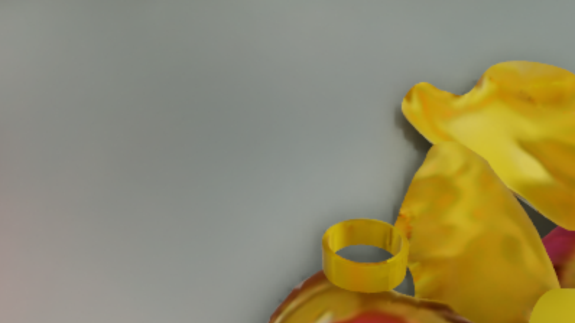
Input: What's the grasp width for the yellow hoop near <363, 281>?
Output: 0.9 in
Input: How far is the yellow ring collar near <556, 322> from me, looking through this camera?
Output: 2.4 in
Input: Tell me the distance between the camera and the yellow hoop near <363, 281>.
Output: 3.2 in
